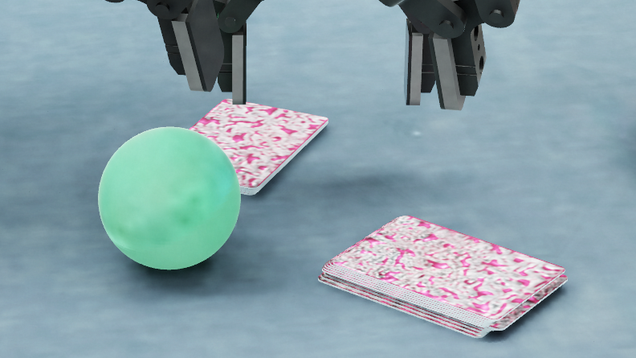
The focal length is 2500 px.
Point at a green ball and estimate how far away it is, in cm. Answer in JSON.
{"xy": [193, 209], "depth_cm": 108.8}
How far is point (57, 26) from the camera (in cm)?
137.9
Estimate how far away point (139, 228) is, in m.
1.09
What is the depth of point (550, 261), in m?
1.14
